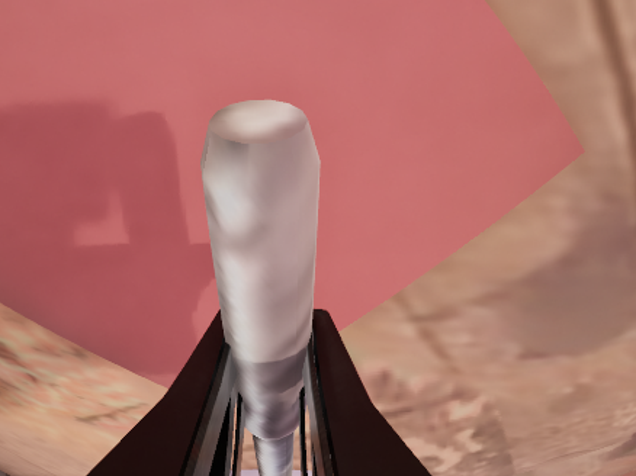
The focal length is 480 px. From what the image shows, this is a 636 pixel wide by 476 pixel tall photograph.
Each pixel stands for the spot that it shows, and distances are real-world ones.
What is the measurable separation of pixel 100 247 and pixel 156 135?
5.6 cm

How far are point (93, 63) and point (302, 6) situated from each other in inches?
2.32

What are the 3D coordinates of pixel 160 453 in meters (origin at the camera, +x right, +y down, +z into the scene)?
(-0.022, 0.031, 0.062)

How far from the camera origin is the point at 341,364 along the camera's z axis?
3.42 inches

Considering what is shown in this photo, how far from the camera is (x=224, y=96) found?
0.408 ft

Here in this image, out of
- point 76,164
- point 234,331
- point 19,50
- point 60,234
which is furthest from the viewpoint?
point 60,234

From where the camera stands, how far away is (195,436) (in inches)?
2.62

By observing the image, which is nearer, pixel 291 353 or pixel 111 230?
pixel 291 353

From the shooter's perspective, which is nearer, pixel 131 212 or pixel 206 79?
pixel 206 79

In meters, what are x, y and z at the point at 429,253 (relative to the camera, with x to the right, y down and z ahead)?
(0.038, 0.005, 0.163)

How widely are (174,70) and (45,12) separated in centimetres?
4.1

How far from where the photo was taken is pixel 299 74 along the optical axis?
12.0cm

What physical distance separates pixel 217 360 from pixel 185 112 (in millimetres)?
73

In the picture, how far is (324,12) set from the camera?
0.109 m

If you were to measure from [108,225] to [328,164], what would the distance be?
0.261ft

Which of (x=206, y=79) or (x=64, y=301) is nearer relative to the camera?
(x=206, y=79)

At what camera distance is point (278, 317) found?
8.1cm

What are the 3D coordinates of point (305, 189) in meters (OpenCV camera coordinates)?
(-0.002, -0.007, 0.067)

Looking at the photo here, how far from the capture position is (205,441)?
6.7 cm

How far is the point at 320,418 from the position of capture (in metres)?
0.072

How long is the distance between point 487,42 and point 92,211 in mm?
134

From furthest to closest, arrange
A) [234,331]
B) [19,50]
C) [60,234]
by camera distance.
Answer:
[60,234] → [19,50] → [234,331]

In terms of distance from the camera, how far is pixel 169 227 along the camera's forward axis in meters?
0.156
